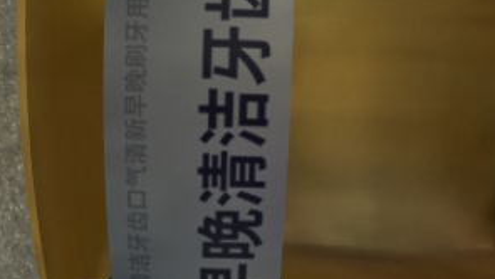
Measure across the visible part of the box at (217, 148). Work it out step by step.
Physical span ≈ 4.9 cm
Opposite edges: (104, 146), (288, 150)
Span in pixels = √((288 − 104)² + (150 − 146)²) = 184 px
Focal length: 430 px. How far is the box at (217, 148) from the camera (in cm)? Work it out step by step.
Depth = focal length × physical span ÷ span in pixels = 430 × 4.9 ÷ 184 = 11.5 cm
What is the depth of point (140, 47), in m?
0.11
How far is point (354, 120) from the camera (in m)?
0.46
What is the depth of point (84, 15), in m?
0.30
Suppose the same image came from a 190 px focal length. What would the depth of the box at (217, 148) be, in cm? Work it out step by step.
Depth = focal length × physical span ÷ span in pixels = 190 × 4.9 ÷ 184 = 5.1 cm
